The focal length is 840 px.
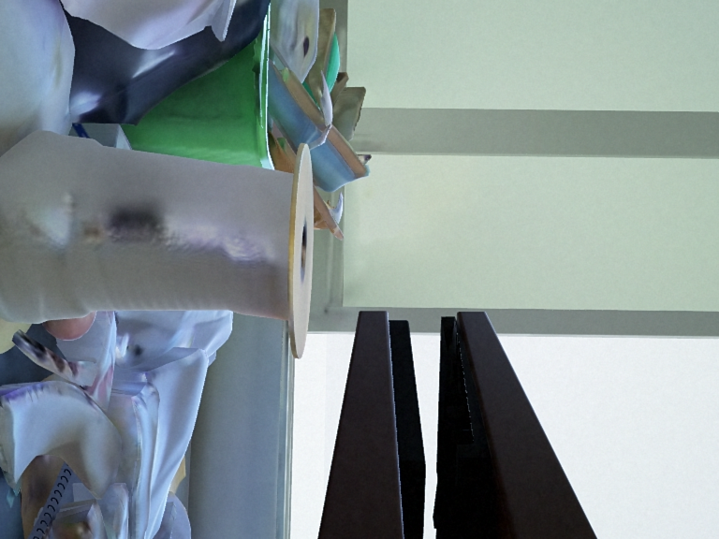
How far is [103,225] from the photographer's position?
40.6 centimetres

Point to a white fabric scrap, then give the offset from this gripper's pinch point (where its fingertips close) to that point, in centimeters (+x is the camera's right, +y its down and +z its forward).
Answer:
[23,428], offset (-18.4, 6.4, 30.7)

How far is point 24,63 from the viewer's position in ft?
1.24

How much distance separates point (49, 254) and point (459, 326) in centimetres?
32.7

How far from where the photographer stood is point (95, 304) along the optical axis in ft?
1.38

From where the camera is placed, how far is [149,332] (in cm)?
59.3

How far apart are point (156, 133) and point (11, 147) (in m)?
0.16

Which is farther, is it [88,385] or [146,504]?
[146,504]

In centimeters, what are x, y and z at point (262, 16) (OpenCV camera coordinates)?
(-6.4, -16.8, 55.5)

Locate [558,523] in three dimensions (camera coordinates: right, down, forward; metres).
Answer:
(0.019, 0.024, 0.080)

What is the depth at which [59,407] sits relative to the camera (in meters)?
0.47

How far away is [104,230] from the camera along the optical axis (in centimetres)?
40.6

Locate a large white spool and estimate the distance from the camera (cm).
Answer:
[91,210], 40.8 cm

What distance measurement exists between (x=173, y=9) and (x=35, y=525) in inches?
11.85

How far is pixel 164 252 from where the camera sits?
0.41 metres

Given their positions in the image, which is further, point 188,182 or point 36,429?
point 36,429

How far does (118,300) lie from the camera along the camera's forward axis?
41.9 cm

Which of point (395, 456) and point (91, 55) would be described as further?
point (91, 55)

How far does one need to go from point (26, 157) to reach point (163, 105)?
0.546 ft
